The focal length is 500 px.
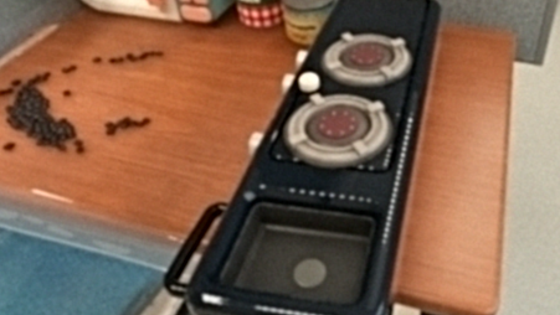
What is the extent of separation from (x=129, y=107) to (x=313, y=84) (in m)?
0.236

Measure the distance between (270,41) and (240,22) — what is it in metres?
0.072

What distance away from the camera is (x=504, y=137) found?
47.9 cm

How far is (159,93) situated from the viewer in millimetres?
619

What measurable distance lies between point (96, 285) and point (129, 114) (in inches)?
32.13

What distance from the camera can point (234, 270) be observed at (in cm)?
38.2

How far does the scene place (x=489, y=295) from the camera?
1.190 ft

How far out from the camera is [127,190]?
1.675 feet

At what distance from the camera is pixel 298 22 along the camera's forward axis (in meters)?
0.633

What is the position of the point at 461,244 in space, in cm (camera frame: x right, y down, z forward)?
(15.3, 7.3, 39.9)

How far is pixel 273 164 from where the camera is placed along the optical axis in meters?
0.418

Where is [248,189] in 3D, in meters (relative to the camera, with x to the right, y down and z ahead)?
(-0.020, 0.024, 0.403)

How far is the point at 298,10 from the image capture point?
2.034 feet
